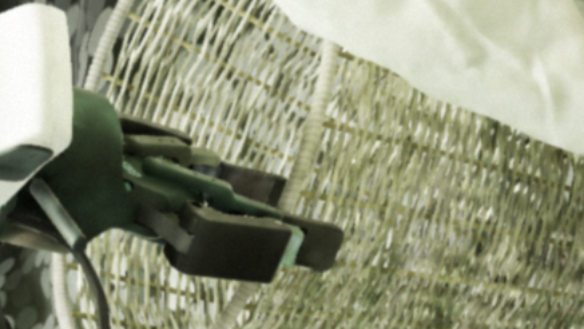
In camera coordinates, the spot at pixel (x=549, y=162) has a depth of 157 cm.
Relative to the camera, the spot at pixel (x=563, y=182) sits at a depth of 157 cm.
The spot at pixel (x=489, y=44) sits 139 cm from the camera.
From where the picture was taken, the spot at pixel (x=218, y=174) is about 149 cm away.
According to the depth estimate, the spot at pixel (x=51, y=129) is 131 cm from the camera.
